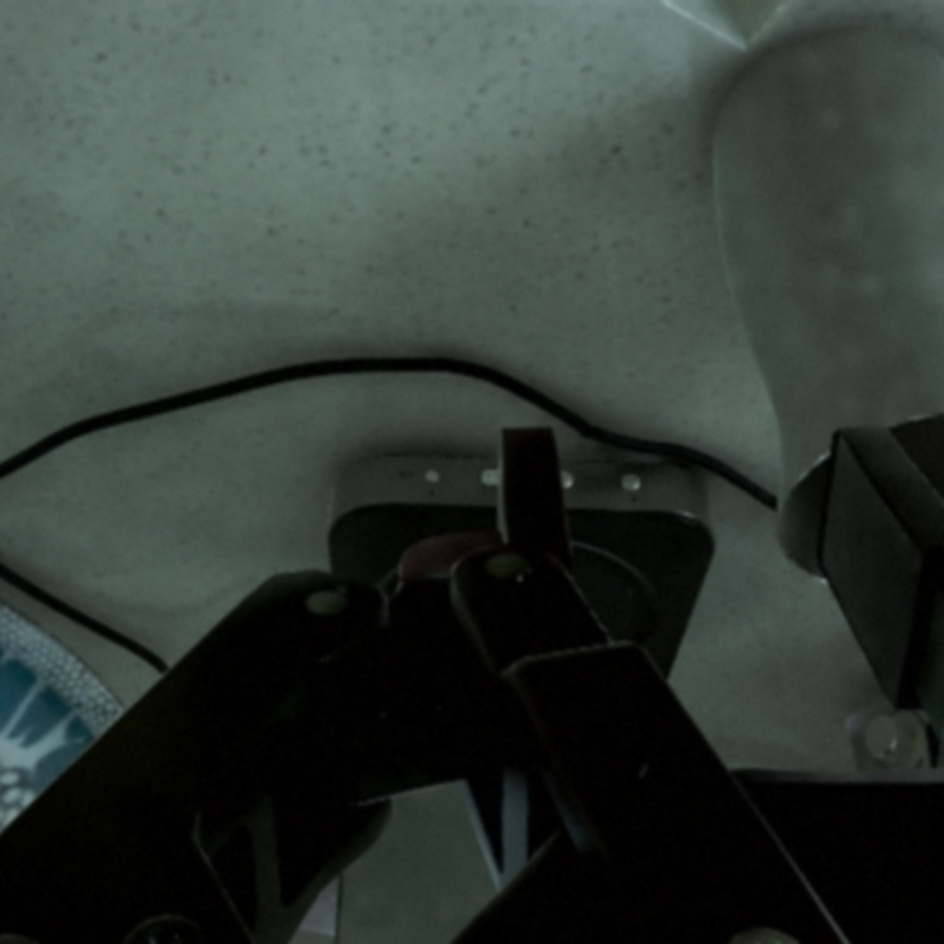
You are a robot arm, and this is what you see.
**what move, relative to the hand itself, reaches the surface at x=495, y=7
Answer in a sentence.**
The TCP reaches the surface at x=495, y=7 after a tool-frame translation of 2.1 cm left, 4.6 cm up and 24.8 cm forward.

**Is the gap between the fingertips and the surface at x=819, y=283 smaller than 10 cm?**
no

**Advance the TCP 20 cm along its approach direction: would it remain short of the surface at x=573, y=254?**
yes

